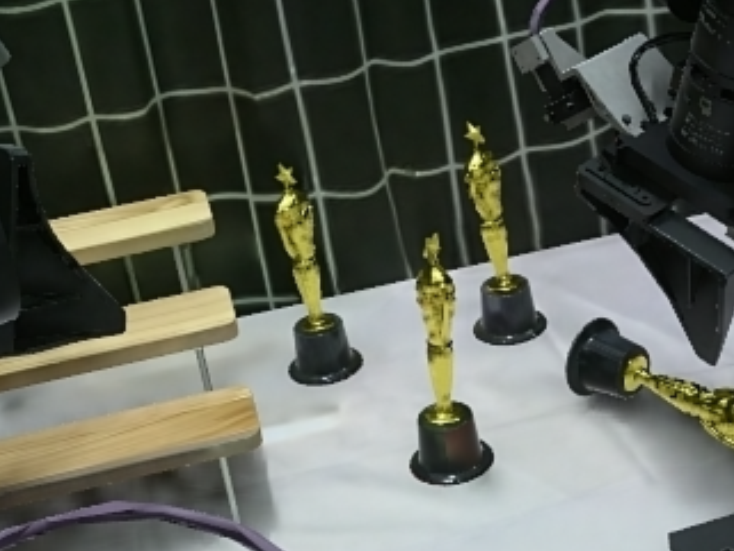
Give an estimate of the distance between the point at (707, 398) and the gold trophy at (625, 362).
~55 millimeters

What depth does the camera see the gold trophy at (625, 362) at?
~947 millimeters

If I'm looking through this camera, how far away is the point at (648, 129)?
~844 millimeters

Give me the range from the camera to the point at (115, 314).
~833 millimeters

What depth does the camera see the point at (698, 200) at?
~811 millimeters

